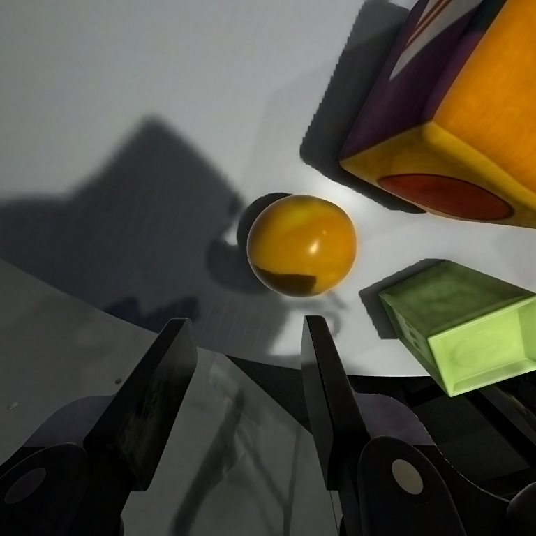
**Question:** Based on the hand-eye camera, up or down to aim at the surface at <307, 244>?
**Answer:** up

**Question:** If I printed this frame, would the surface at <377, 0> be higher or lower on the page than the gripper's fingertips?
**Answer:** higher

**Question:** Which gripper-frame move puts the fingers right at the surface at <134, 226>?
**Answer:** 8.8 centimetres left / 2.6 centimetres up / 8.2 centimetres forward

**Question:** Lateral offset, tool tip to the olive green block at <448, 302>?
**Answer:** 11.7 centimetres right

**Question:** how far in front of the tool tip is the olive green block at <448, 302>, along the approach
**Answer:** 4.4 centimetres

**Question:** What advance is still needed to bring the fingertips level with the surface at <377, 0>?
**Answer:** 8.2 centimetres

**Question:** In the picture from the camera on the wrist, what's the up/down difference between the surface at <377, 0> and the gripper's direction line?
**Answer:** 13.8 centimetres up

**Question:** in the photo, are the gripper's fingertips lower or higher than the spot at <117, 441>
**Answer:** higher

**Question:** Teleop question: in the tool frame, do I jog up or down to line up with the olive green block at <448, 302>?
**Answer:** down

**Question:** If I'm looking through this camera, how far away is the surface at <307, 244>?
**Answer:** 8.8 centimetres

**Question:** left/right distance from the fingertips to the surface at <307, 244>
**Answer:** 2.5 centimetres right

